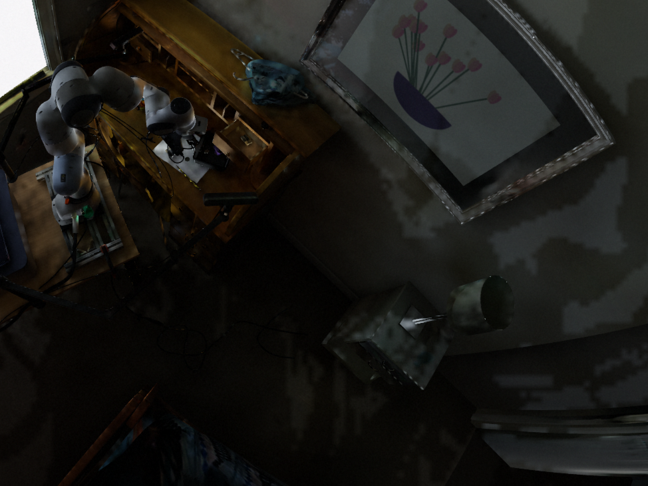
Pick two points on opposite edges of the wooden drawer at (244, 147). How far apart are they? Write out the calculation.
Real size ≈ 20.0 cm
Opposite edges: (224, 129), (257, 160)
Size in the image = √((257 − 224)² + (160 − 129)²) = 45 px
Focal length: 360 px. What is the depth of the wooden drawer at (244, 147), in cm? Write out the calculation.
Distance from the camera = focal length × real size / size in the image = 360 × 20.0 / 45 = 160.0 cm
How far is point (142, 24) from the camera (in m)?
1.353
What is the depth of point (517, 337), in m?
1.661
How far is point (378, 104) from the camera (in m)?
1.281
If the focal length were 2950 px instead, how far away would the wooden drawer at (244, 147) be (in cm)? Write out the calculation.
Distance from the camera = focal length × real size / size in the image = 2950 × 20.0 / 45 = 1311.1 cm
